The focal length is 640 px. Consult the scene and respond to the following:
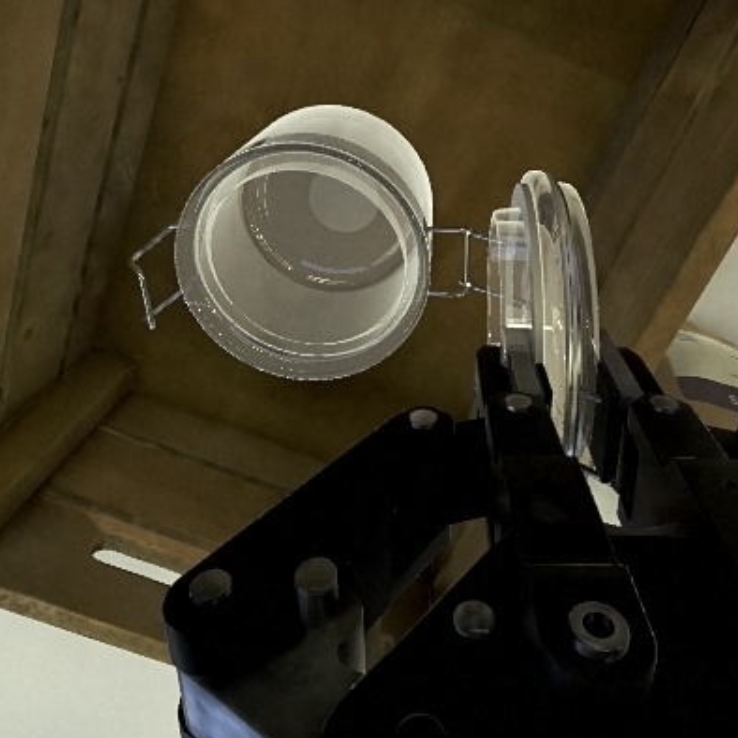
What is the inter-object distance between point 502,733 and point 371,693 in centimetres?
1.4

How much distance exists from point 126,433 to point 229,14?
212 millimetres

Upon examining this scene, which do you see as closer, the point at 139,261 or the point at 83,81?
the point at 83,81

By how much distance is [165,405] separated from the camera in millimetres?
371

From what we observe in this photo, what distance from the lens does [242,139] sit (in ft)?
0.97

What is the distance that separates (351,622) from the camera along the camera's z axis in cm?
9.0

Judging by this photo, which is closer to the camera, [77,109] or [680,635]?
[680,635]

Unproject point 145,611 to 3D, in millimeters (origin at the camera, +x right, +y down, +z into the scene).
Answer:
(-86, 92, 270)

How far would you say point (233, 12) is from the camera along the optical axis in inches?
10.57

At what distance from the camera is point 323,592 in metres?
0.09

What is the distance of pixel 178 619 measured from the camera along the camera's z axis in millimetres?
83

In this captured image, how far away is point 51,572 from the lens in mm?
269

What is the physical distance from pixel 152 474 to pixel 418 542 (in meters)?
0.24

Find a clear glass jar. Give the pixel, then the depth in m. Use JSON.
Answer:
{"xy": [324, 270], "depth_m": 0.315}

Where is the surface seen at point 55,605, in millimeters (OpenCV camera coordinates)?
(-115, 85, 259)

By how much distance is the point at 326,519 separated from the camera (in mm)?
97

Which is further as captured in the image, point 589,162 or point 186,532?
point 186,532

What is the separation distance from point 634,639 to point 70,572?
0.834 ft
